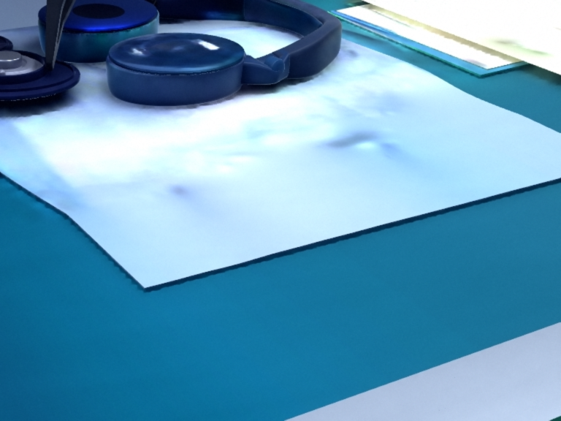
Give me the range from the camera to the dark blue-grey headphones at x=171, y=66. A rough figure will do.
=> Around 65 cm
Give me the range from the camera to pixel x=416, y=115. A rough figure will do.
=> Around 67 cm
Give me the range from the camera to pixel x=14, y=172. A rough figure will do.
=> Around 56 cm
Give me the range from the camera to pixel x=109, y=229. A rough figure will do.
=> Around 52 cm
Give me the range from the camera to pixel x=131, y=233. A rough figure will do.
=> Around 51 cm
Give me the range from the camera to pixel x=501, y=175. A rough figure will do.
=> Around 60 cm
